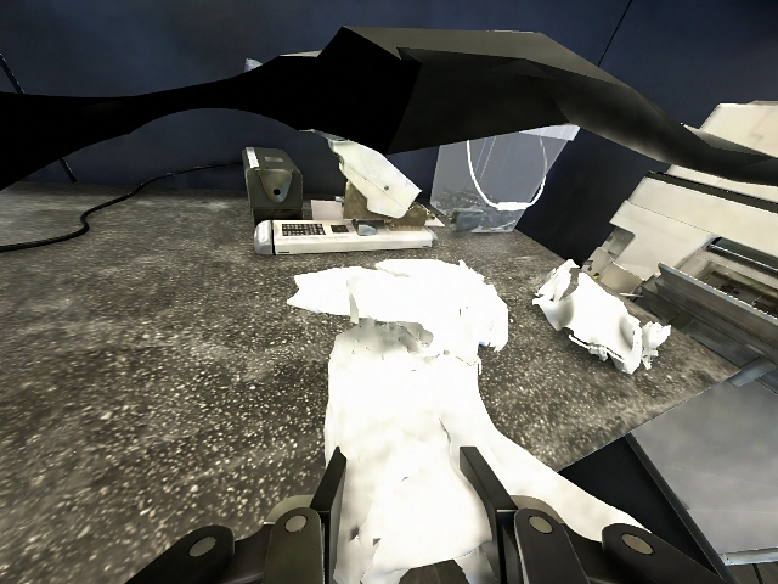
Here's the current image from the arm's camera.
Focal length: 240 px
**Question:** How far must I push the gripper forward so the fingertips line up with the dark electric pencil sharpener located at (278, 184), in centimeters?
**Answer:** 24.4

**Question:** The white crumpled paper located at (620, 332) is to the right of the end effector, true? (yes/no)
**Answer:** Yes

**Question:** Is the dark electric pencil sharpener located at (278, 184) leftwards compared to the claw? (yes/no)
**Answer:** Yes

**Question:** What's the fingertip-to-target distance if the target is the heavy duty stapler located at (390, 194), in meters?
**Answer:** 0.368

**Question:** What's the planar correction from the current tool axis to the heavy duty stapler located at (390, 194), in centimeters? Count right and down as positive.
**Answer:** [-0.4, -26.6]

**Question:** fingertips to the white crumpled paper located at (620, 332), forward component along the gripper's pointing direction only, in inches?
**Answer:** 6.5

